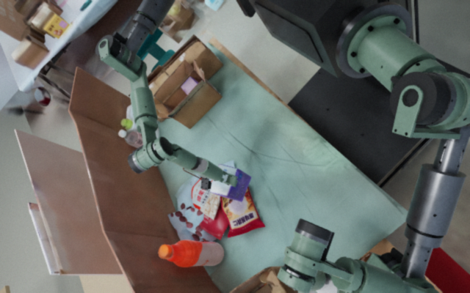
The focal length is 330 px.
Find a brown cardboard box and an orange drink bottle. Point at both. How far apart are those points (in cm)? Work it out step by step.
Brown cardboard box: pixel (191, 102), depth ≈ 142.6 cm
Orange drink bottle: pixel (204, 254), depth ≈ 114.0 cm
Difference across the image ≈ 56.8 cm
Depth difference = 142.6 - 114.0 = 28.6 cm
Straight-line distance = √(difference across the image² + depth difference²) = √(56.8² + 28.6²) = 63.6 cm
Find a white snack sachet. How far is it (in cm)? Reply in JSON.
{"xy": [179, 225], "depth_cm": 132.0}
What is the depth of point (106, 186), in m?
1.152
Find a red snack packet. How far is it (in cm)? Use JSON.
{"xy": [220, 227], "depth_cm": 125.1}
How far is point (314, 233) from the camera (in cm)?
51.6
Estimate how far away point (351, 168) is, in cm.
112.5
